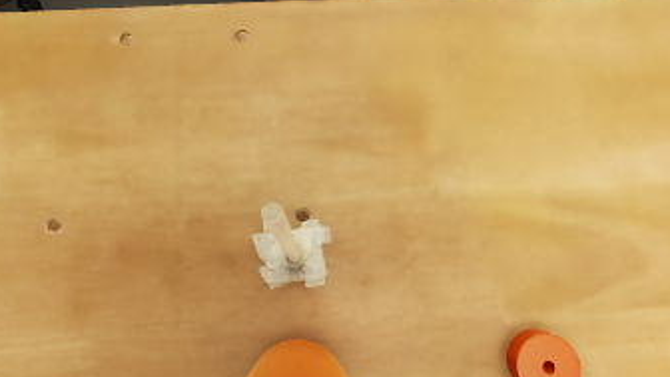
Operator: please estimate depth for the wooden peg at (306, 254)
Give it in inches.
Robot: 7 in
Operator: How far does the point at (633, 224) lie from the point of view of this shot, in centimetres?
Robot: 21 cm
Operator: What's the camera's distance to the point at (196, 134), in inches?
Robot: 7 in
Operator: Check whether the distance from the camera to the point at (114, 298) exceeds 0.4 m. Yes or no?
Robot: no
